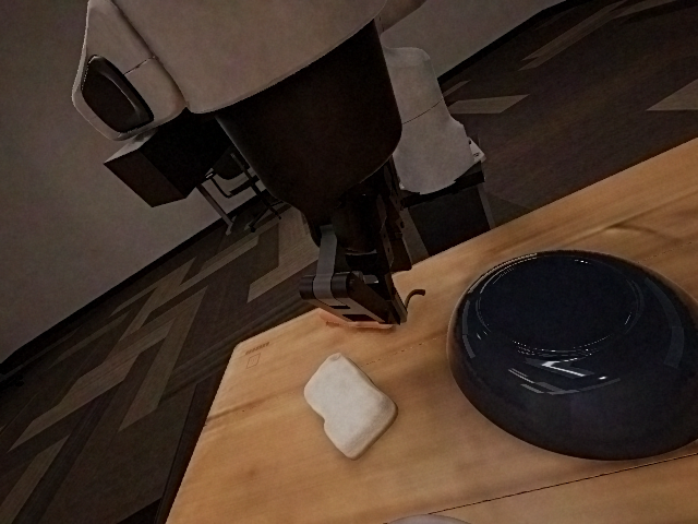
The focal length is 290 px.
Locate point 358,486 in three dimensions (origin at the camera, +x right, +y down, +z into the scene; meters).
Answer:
(0.008, 0.199, 0.259)

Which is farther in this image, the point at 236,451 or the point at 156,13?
the point at 236,451

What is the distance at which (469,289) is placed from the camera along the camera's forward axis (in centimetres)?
30.3

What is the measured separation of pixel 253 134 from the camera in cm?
10.8

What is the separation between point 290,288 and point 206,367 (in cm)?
60.3

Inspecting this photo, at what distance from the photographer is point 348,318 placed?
0.168 meters

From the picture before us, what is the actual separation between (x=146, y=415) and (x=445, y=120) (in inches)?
73.10

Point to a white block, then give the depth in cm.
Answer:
(353,397), 30.1 cm

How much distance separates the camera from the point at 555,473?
203 millimetres

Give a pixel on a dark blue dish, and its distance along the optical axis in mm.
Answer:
(606,316), 210 mm

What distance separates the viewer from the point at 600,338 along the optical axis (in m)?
0.200

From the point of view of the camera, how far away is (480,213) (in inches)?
22.87

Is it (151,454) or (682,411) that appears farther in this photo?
(151,454)

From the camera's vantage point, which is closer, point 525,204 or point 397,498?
point 397,498

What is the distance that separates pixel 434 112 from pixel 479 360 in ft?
1.452

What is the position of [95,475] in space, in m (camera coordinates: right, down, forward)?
(-1.150, 0.967, 1.322)

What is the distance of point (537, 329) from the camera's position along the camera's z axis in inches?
9.00

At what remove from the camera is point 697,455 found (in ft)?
0.583

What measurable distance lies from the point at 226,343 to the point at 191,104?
173.8cm
